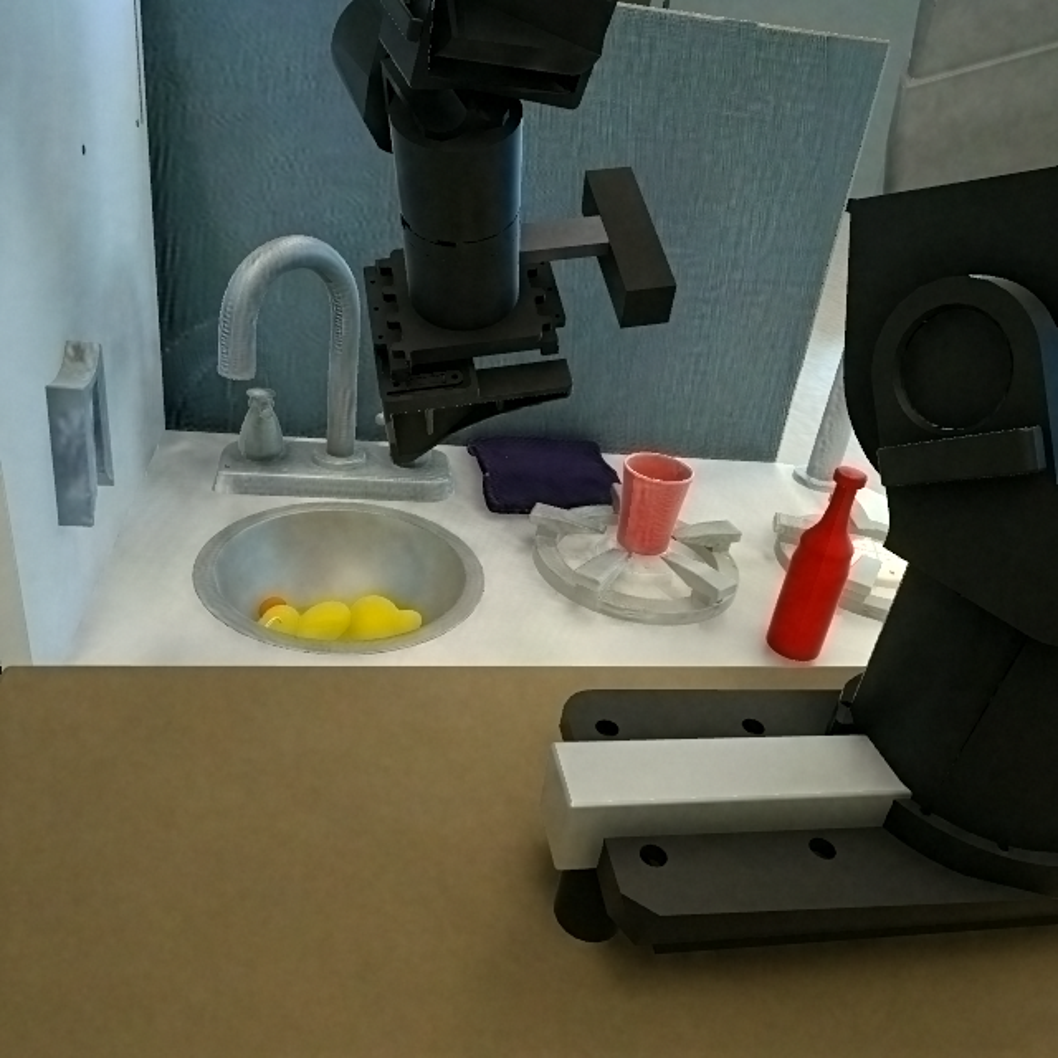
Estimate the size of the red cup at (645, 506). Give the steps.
True size ≈ 6.5 cm
Edges: (630, 551), (663, 454)
Apparent size = √((663 − 630)² + (551 − 454)²) = 102 px
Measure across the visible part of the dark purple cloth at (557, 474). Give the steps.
True size ≈ 10.3 cm
Edges: (482, 474), (616, 474)
Apparent size = 616 − 482 = 134 px
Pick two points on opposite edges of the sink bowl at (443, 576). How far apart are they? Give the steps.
True size ≈ 16.2 cm
Edges: (191, 577), (484, 577)
Apparent size = 484 − 191 = 293 px
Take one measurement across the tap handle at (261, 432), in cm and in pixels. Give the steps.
True size ≈ 4.7 cm
Edges: (261, 388), (261, 461)
Apparent size = 461 − 388 = 73 px
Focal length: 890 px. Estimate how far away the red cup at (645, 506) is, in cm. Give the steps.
Depth = focal length × true size ÷ apparent size = 890 × 6.5 ÷ 102 = 56.7 cm
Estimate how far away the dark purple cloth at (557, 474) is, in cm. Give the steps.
Depth = focal length × true size ÷ apparent size = 890 × 10.3 ÷ 134 = 68.4 cm
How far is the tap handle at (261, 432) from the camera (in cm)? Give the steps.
Depth = focal length × true size ÷ apparent size = 890 × 4.7 ÷ 73 = 57.3 cm
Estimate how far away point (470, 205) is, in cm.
38.7
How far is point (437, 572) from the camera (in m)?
0.562
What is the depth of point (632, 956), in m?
0.211
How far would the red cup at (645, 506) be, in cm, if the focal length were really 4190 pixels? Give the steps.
Depth = focal length × true size ÷ apparent size = 4190 × 6.5 ÷ 102 = 267.0 cm
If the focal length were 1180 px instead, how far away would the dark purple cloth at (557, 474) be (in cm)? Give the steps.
Depth = focal length × true size ÷ apparent size = 1180 × 10.3 ÷ 134 = 90.7 cm
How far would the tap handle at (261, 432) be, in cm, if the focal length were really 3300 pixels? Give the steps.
Depth = focal length × true size ÷ apparent size = 3300 × 4.7 ÷ 73 = 212.5 cm
